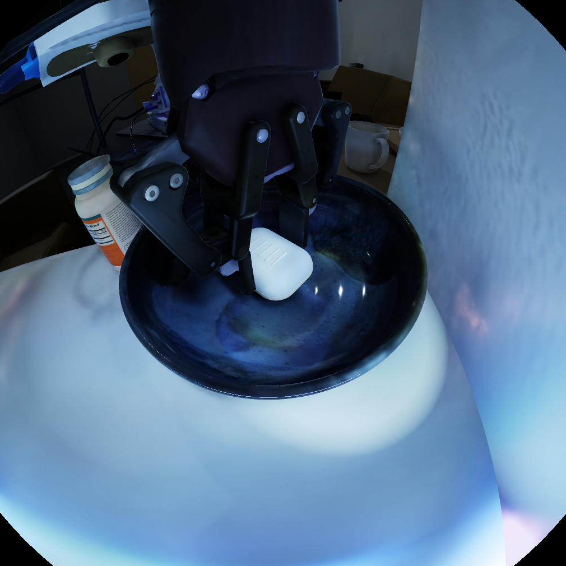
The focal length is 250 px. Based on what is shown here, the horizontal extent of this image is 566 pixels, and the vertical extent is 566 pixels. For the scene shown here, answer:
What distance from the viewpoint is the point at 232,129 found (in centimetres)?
8.2

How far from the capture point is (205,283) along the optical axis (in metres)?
0.185

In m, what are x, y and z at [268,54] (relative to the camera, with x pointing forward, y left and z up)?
(0.052, 0.004, 0.067)

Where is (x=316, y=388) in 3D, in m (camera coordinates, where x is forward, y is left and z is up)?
(0.086, -0.012, -0.039)

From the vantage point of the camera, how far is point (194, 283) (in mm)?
182

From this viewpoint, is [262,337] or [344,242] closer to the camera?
[262,337]

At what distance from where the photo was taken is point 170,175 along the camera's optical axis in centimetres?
7.1

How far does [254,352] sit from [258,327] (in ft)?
0.073

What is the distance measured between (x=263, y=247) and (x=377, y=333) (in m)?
0.093

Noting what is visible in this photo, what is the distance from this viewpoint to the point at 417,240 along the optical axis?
0.133 metres

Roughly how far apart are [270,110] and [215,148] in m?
0.031

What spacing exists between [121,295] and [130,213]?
0.355 feet

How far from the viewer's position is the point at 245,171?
0.304 feet

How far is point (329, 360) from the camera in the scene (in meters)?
0.138

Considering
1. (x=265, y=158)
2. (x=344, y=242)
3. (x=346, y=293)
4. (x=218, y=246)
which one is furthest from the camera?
(x=344, y=242)

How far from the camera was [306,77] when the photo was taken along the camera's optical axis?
8.8 cm

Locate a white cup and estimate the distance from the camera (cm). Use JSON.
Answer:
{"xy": [358, 151], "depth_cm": 44.2}
